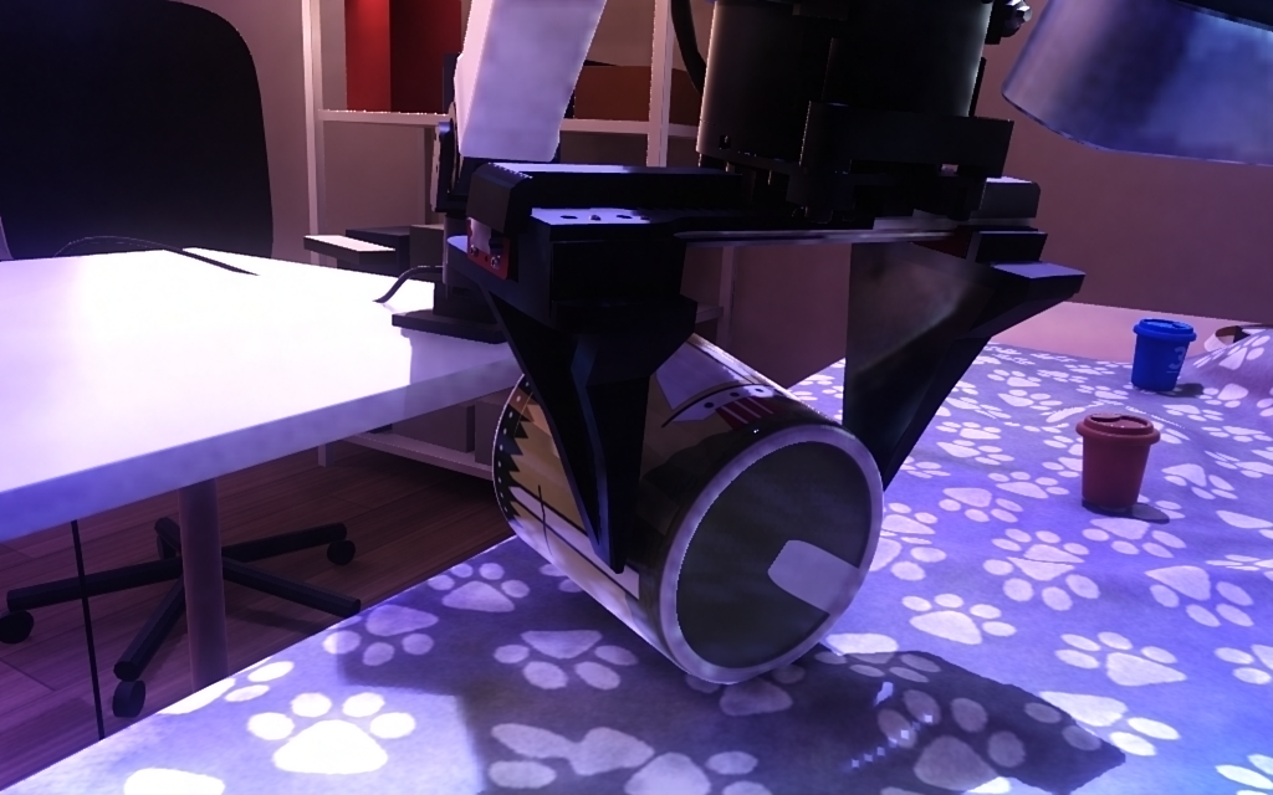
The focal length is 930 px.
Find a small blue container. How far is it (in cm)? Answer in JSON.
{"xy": [1155, 348], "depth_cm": 62.9}
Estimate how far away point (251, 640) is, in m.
1.685
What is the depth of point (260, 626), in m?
1.733
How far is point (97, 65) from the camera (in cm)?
166.4
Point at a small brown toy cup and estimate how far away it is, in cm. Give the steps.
Position in the image: (1108, 463)
Edges: (1118, 413), (1118, 508)
Size in pixels = 508 − 413 = 95 px
True size ≈ 4.2 cm
Distance from the camera = focal length × true size ÷ size in pixels = 930 × 4.2 ÷ 95 = 41.1 cm
